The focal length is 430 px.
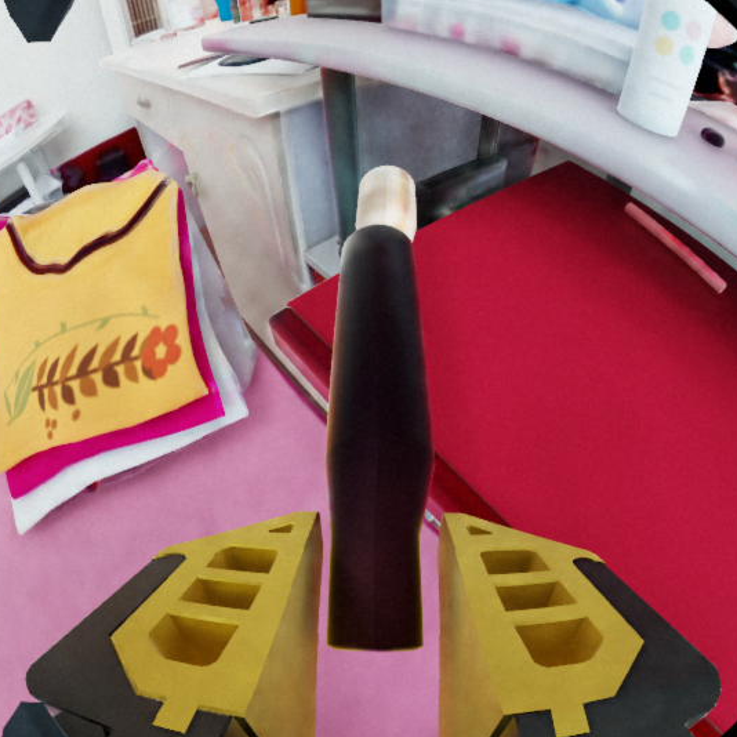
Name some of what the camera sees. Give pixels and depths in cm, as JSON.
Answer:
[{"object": "folded orange shirt", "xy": [44, 280], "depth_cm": 27.5}, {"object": "dark cylinder", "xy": [380, 366], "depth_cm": 9.5}]

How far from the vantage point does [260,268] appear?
70.8 centimetres

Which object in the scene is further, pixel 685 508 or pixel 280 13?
pixel 280 13

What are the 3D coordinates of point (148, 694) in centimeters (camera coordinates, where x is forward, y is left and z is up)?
(3.1, 2.3, -3.3)

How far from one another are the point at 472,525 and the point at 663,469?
0.105 metres

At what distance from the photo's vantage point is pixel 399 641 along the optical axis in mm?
62

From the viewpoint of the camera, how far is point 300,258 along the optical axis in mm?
562

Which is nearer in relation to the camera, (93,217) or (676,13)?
(676,13)

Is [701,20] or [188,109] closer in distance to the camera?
[701,20]

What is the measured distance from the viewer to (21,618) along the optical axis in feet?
0.702

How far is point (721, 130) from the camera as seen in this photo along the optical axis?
6.65 inches

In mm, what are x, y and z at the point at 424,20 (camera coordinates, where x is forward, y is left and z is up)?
(223, -36, 236)

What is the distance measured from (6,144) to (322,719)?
68.90 inches

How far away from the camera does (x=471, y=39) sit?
21.0 cm

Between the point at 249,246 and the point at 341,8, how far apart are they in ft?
1.488

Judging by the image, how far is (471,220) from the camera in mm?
220

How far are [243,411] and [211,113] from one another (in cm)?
45.8

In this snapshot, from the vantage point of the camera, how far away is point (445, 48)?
0.204 meters
